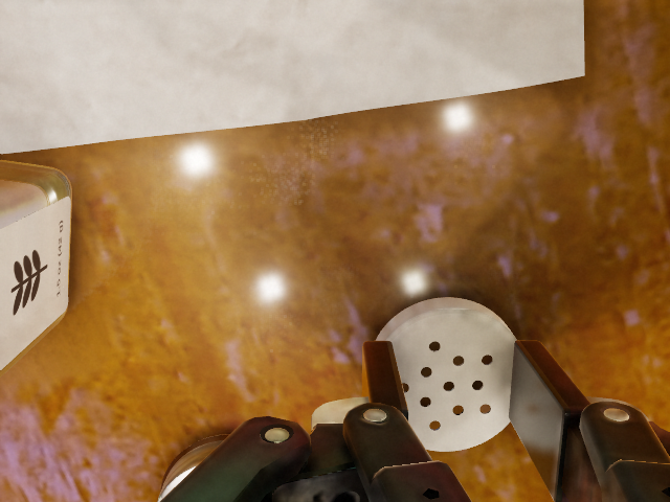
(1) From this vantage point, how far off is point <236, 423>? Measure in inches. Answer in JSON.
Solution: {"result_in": 7.5}
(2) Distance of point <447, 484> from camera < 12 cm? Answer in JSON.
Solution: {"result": true}
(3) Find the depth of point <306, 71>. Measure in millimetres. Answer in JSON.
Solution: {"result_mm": 163}
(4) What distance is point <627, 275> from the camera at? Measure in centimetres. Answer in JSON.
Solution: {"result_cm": 18.0}
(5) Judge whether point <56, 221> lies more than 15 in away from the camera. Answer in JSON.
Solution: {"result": false}
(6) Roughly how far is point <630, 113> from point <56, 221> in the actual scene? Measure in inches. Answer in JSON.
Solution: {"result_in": 5.7}
